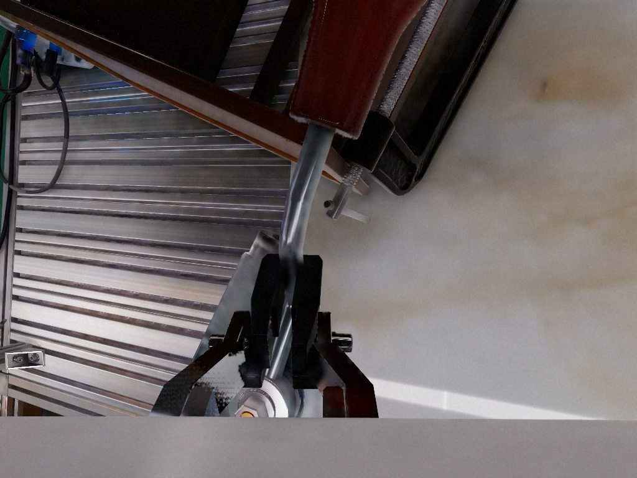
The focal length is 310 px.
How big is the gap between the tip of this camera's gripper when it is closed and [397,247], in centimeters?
21.3

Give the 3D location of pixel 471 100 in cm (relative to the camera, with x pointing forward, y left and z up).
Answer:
(32.0, -16.0, 14.5)

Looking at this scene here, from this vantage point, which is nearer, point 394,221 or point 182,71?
point 182,71

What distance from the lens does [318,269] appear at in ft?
0.458

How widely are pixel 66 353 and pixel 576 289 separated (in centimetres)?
71.1

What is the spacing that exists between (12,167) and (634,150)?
34.34 inches

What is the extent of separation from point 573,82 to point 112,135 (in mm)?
603

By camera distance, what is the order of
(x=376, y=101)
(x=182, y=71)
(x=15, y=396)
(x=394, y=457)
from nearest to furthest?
(x=394, y=457)
(x=182, y=71)
(x=376, y=101)
(x=15, y=396)

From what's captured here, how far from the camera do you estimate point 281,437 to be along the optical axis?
64 millimetres

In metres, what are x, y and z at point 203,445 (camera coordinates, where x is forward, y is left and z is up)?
(0.062, 0.023, -0.042)

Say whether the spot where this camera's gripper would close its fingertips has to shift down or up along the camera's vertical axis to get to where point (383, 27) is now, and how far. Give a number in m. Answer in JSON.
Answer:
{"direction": "up", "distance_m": 0.083}

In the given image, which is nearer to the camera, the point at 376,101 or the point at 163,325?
the point at 376,101

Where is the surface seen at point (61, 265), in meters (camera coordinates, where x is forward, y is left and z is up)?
(0.509, 0.427, -0.044)

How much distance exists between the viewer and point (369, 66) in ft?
0.327

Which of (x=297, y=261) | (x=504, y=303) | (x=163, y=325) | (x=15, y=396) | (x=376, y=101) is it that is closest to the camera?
(x=297, y=261)

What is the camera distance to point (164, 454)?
61 millimetres

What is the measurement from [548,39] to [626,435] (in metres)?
0.371

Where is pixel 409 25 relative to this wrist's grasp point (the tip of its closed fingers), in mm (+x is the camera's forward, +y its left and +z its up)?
(102, -88, 196)

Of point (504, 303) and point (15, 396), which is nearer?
point (504, 303)

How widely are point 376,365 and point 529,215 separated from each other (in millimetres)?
226

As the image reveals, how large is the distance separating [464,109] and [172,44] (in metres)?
0.333

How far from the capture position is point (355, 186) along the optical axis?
0.293m

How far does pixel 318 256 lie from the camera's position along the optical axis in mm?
150

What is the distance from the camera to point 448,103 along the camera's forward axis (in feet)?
0.930

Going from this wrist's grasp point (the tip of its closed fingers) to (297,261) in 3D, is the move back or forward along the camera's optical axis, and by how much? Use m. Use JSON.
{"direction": "back", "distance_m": 0.028}

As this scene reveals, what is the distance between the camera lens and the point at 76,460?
60 millimetres

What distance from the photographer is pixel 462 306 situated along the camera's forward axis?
0.323 meters
